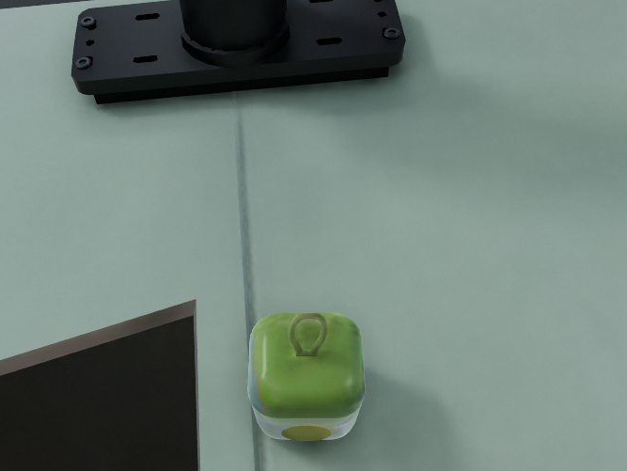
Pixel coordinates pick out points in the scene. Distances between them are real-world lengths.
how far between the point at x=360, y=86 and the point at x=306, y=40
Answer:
4.2 centimetres.
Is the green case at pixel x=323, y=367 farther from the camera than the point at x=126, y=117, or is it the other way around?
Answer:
The point at x=126, y=117.
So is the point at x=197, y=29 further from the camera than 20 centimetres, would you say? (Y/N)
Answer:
Y.
